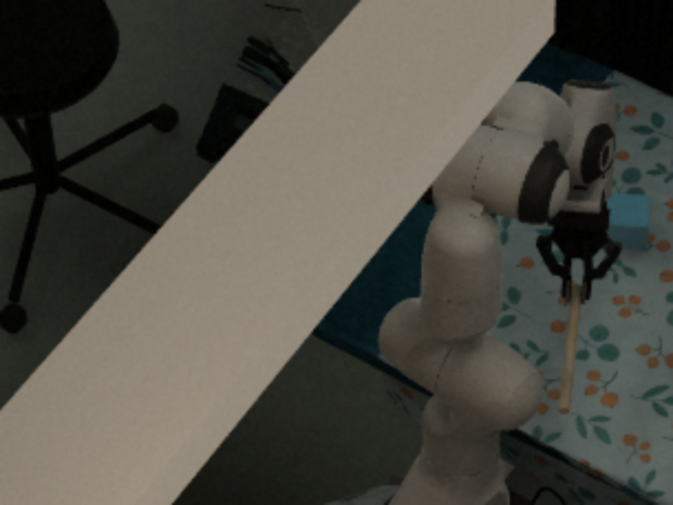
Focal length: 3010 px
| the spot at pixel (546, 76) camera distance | 501 centimetres |
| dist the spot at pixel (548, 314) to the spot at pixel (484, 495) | 44 centimetres |
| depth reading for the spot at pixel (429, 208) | 484 centimetres |
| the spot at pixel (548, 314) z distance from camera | 469 centimetres |
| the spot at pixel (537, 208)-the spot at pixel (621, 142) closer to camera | The spot at pixel (537, 208) |
